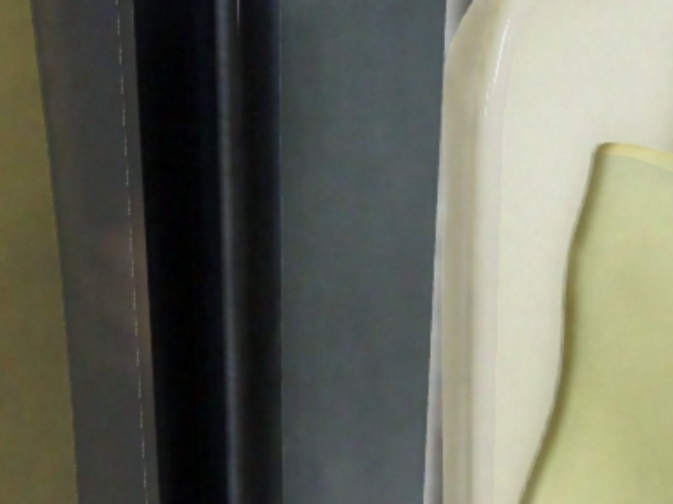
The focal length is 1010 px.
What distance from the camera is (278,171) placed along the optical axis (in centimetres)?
16.7

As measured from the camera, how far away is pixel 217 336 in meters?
0.176

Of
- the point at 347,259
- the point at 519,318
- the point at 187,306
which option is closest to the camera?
the point at 519,318

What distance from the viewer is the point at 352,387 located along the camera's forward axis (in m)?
0.210

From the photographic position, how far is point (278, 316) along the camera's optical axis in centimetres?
17.6

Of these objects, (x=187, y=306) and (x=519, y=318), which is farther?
(x=187, y=306)

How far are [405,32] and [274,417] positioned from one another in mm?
76

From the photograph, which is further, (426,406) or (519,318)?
(426,406)

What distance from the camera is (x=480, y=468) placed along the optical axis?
0.073 m

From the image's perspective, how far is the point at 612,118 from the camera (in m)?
0.109

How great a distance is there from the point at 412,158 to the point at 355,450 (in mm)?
63

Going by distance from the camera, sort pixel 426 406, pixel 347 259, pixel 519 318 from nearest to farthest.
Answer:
1. pixel 519 318
2. pixel 347 259
3. pixel 426 406

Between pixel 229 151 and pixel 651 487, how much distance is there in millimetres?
84

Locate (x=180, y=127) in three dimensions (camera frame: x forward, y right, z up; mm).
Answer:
(164, -25, 20)

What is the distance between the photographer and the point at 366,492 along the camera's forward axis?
225 millimetres

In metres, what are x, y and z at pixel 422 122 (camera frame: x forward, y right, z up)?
(0.205, 0.018, 0.027)

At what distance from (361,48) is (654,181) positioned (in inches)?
3.61

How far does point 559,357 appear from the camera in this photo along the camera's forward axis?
11.4 cm

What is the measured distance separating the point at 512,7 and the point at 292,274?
0.128 meters

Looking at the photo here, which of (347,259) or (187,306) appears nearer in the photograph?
(187,306)

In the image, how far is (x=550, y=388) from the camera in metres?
0.114

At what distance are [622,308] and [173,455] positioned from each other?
10.1 cm

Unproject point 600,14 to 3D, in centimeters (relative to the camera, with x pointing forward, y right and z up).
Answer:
(9.2, 2.5, 2.2)
